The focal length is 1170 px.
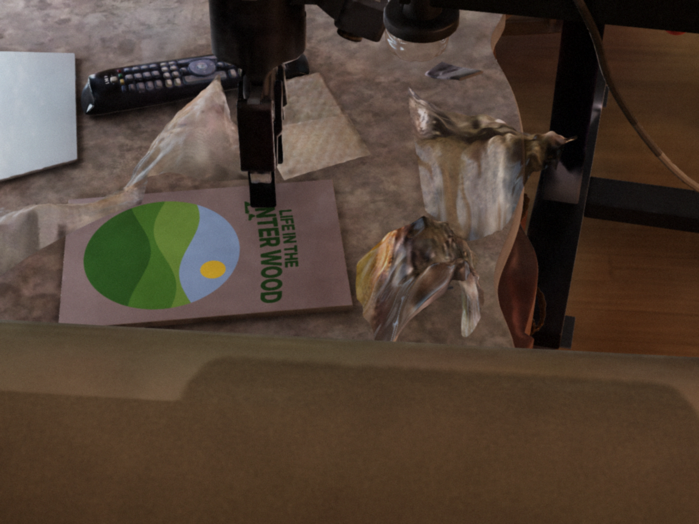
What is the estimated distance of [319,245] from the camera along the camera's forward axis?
963mm

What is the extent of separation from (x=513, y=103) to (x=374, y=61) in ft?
0.485

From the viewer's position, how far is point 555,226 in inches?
63.89

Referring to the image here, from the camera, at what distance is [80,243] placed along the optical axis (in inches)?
38.18

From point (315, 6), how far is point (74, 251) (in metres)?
0.418

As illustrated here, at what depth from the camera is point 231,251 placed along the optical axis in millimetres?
960

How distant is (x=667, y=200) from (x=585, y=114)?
0.209 m

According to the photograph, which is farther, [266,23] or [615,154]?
[615,154]

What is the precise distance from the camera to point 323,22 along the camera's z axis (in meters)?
1.209

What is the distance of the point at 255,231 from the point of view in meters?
0.976

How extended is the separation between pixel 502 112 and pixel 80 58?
0.424 metres

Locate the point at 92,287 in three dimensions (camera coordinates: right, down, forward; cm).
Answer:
(-20.5, 2.0, 93.3)

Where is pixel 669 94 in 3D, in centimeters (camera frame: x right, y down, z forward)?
(55.1, -28.9, 201.8)

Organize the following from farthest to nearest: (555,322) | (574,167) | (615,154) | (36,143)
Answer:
(615,154), (574,167), (555,322), (36,143)

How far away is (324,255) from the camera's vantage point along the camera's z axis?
0.955 meters

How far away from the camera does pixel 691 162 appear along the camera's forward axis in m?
1.887

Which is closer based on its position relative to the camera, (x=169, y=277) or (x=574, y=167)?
(x=169, y=277)
